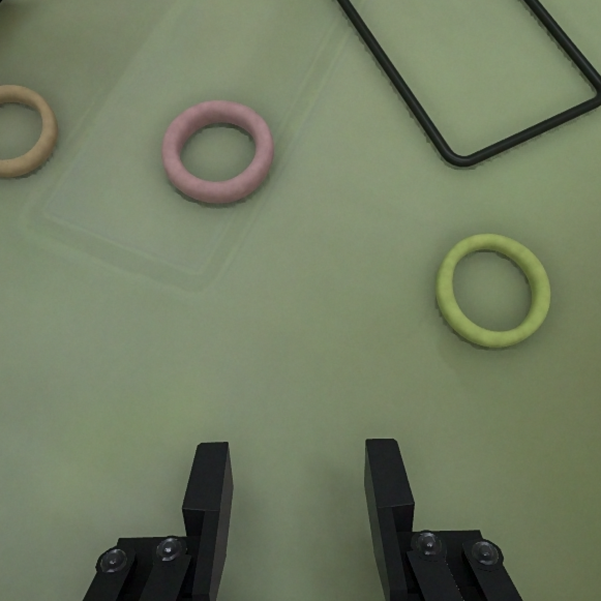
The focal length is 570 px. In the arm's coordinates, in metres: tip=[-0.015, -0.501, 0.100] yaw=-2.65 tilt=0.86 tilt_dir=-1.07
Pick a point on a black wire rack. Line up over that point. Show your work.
Black wire rack: pixel (485, 151)
Going straight down, the gripper lands at: (296, 477)
Offset right in the image ≈ 0.071 m
Offset up in the image ≈ 0.114 m
Image right, in the arm's axes = (cos(yaw), sin(yaw)) = (cos(-2.65), sin(-2.65)) = (-0.882, -0.472)
Image up, in the arm's axes = (-sin(yaw), cos(yaw)) = (0.472, -0.882)
Move = offset right × image right + offset up × image up = 0.071 × (-0.882, -0.472) + 0.114 × (0.472, -0.882) = (-0.009, -0.134) m
Target = tip + move = (-0.015, -0.501) + (-0.009, -0.134) = (-0.024, -0.635) m
Length of the move = √((-0.009)² + (-0.134)²) = 0.134 m
Lined up before moving (within 0.02 m)? 0.134 ≥ 0.02, so no
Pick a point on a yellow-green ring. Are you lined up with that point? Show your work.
Yellow-green ring: pixel (540, 313)
Going straight down, the gripper lands at: (296, 477)
Offset right in the image ≈ 0.080 m
Offset up in the image ≈ 0.050 m
Image right, in the arm's axes = (cos(yaw), sin(yaw)) = (cos(-2.65), sin(-2.65)) = (-0.882, -0.472)
Image up, in the arm's axes = (-sin(yaw), cos(yaw)) = (0.472, -0.882)
Move = offset right × image right + offset up × image up = 0.080 × (-0.882, -0.472) + 0.050 × (0.472, -0.882) = (-0.047, -0.082) m
Target = tip + move = (-0.015, -0.501) + (-0.047, -0.082) = (-0.062, -0.583) m
Length of the move = √((-0.047)² + (-0.082)²) = 0.095 m
Lined up (within 0.02 m)? 0.095 ≥ 0.02, so no
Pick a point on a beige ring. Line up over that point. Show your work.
Beige ring: pixel (5, 96)
Going straight down, the gripper lands at: (296, 477)
Offset right in the image ≈ -0.113 m
Offset up in the image ≈ 0.140 m
Image right, in the arm's axes = (cos(yaw), sin(yaw)) = (cos(-2.65), sin(-2.65)) = (-0.882, -0.472)
Image up, in the arm's axes = (-sin(yaw), cos(yaw)) = (0.472, -0.882)
Move = offset right × image right + offset up × image up = -0.113 × (-0.882, -0.472) + 0.140 × (0.472, -0.882) = (0.166, -0.070) m
Target = tip + move = (-0.015, -0.501) + (0.166, -0.070) = (0.151, -0.571) m
Length of the move = √(0.166² + (-0.070)²) = 0.180 m
Lined up before moving (within 0.02 m)? 0.180 ≥ 0.02, so no
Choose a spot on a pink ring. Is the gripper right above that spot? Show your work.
Pink ring: pixel (234, 114)
Going straight down, the gripper lands at: (296, 477)
Offset right in the image ≈ -0.023 m
Offset up in the image ≈ 0.129 m
Image right, in the arm's axes = (cos(yaw), sin(yaw)) = (cos(-2.65), sin(-2.65)) = (-0.882, -0.472)
Image up, in the arm's axes = (-sin(yaw), cos(yaw)) = (0.472, -0.882)
Move = offset right × image right + offset up × image up = -0.023 × (-0.882, -0.472) + 0.129 × (0.472, -0.882) = (0.081, -0.103) m
Target = tip + move = (-0.015, -0.501) + (0.081, -0.103) = (0.066, -0.604) m
Length of the move = √(0.081² + (-0.103)²) = 0.131 m
Lined up (within 0.02 m)? 0.131 ≥ 0.02, so no
